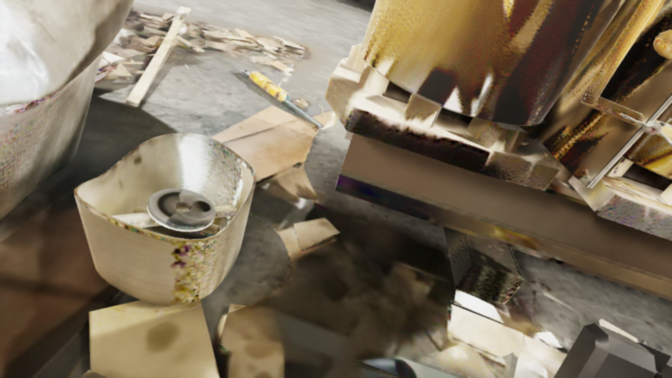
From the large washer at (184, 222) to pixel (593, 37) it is 36.2 centimetres.
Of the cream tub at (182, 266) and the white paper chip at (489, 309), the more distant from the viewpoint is the white paper chip.
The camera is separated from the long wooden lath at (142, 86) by 53.2 centimetres.
